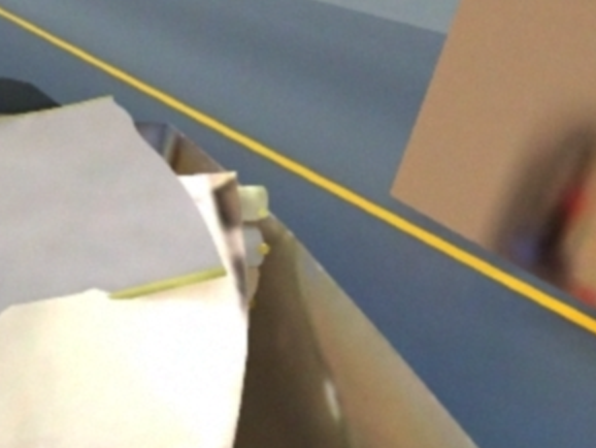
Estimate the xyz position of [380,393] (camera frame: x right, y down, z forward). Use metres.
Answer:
(0.056, 0.124, 0.477)

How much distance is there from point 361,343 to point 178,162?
39.8cm

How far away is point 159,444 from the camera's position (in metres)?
0.353

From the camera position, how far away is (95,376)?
1.210 feet

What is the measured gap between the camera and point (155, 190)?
48.5 centimetres

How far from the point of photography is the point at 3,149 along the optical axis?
0.522 metres

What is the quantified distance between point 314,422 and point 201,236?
197mm

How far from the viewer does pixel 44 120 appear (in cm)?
59.9

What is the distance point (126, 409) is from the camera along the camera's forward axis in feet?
1.185

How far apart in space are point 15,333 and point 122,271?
88 millimetres

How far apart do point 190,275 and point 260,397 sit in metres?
0.222

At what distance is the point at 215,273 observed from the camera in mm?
447

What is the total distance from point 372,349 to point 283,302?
124 mm

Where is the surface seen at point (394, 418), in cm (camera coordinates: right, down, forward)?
(6.4, 13.7, 46.3)

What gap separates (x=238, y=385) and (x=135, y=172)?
0.201 meters

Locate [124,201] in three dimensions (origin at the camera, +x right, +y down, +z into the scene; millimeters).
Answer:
(-138, -18, 473)

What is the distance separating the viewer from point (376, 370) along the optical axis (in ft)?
1.579

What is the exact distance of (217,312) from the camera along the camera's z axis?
0.445m
